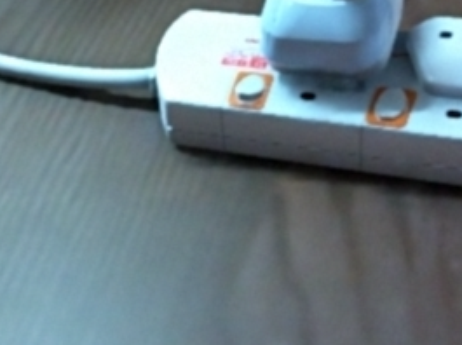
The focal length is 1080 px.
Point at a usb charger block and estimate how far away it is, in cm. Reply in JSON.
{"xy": [360, 25], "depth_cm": 39.0}
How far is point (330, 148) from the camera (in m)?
0.408
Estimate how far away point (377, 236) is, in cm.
38.5
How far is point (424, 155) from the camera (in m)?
0.393
